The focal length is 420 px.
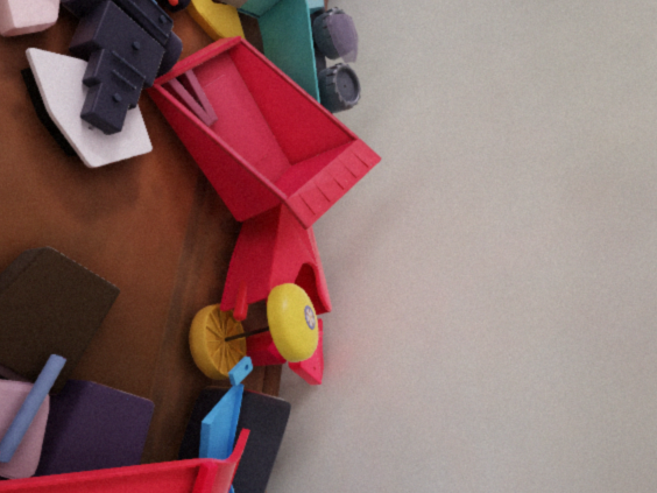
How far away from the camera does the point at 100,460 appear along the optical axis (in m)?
0.261

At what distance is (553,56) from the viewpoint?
511 millimetres

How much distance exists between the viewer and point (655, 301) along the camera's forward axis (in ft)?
1.255

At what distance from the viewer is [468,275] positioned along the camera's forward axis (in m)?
0.465

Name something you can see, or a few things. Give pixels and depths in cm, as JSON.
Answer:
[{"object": "red toy dump truck", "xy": [230, 166], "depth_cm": 36.9}, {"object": "white slab", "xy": [56, 71], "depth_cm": 28.5}, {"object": "dark navy blocky toy", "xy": [115, 70], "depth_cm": 30.6}, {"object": "pale pink block", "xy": [40, 2], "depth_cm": 28.4}]

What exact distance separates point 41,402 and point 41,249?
91mm

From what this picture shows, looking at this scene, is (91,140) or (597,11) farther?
(597,11)

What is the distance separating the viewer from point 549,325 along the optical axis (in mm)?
414

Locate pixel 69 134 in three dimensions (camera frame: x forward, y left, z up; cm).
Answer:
(28.8, 17.2, 7.4)

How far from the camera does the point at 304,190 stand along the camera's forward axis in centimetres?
37.6

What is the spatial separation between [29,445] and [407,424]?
0.330m

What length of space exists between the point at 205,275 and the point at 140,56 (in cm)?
19.6

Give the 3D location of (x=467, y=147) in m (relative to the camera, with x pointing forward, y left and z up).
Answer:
(0.519, -0.172, 0.122)

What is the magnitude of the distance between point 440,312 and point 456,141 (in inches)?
8.57

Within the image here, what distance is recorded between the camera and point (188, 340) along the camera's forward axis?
0.393m

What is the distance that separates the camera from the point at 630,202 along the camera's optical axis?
420mm

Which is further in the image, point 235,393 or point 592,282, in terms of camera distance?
point 592,282

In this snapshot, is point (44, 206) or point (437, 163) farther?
point (437, 163)
